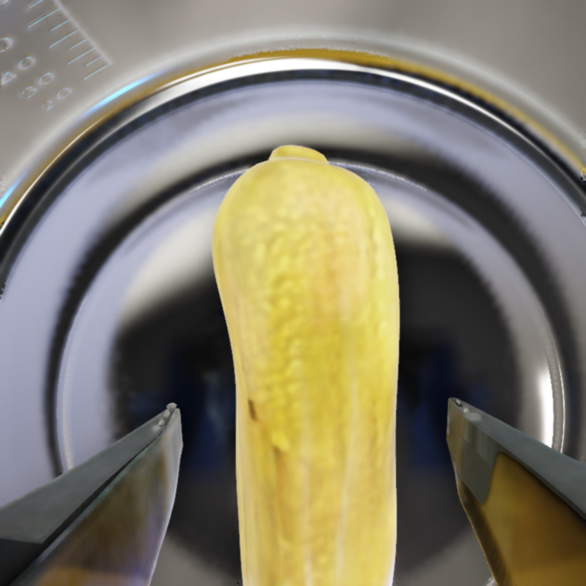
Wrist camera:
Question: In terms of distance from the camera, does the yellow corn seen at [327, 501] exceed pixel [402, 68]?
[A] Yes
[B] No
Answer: B

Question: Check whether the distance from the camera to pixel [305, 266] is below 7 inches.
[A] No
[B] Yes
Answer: B

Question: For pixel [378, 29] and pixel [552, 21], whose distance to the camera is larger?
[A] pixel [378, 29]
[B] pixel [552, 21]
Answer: A

